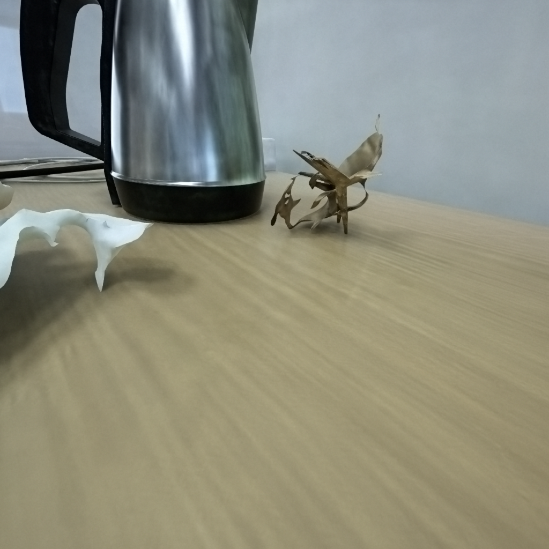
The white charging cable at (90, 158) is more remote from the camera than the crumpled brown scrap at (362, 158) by 31.6 centimeters.
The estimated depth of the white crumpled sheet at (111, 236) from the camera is 12.7 centimeters.
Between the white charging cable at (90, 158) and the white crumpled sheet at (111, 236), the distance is 51.3 centimeters.
